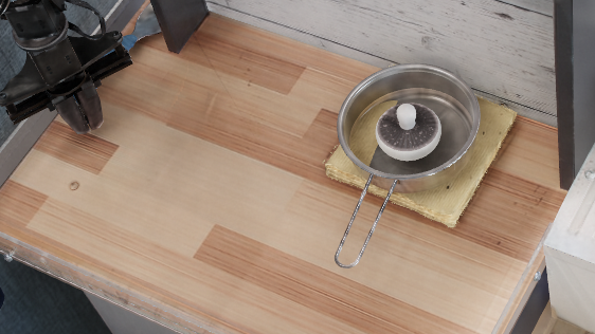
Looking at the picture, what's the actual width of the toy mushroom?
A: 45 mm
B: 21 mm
A

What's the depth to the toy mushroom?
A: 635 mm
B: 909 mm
B

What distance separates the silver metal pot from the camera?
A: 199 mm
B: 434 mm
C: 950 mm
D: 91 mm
C

